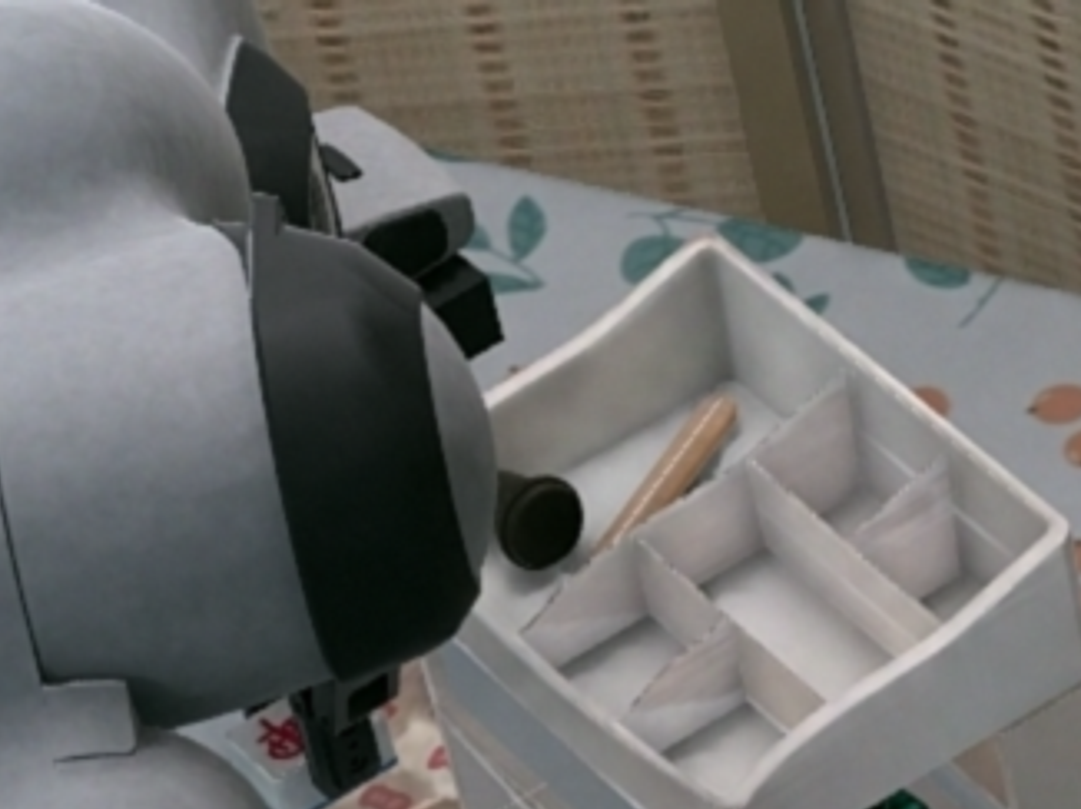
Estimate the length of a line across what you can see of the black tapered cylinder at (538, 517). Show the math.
Actual span ≈ 3.1 cm
Edge pixels: (534, 570), (542, 474)
Apparent span = √((542 − 534)² + (570 − 474)²) = 96 px
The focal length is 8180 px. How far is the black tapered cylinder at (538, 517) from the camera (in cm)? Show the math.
Depth = focal length × actual span ÷ apparent span = 8180 × 3.1 ÷ 96 = 264.1 cm
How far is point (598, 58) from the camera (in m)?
3.27
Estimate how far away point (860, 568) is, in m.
2.54
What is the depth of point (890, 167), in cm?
328.2
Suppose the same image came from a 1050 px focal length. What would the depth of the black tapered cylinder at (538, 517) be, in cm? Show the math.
Depth = focal length × actual span ÷ apparent span = 1050 × 3.1 ÷ 96 = 33.9 cm
